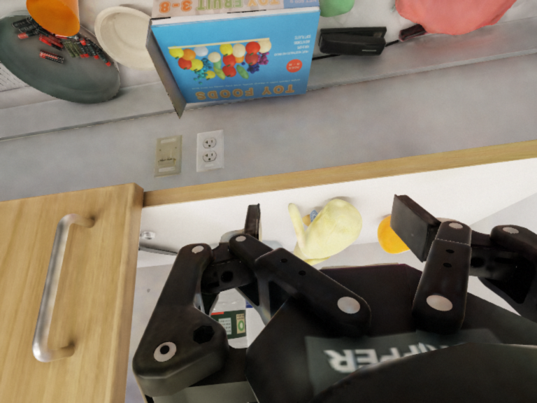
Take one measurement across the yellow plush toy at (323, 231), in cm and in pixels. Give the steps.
Physical span ≈ 7.0 cm
Endpoints: (295, 234), (361, 229)
Span in the image = √((361 - 295)² + (234 - 229)²) = 66 px
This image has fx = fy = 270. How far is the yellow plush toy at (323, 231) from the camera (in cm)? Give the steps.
Depth = focal length · physical span / span in the image = 270 · 7.0 / 66 = 28.6 cm
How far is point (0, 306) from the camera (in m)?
0.23
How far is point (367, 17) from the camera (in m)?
0.64
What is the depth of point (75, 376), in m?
0.20
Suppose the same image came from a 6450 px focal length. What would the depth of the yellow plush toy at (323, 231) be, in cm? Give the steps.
Depth = focal length · physical span / span in the image = 6450 · 7.0 / 66 = 684.1 cm
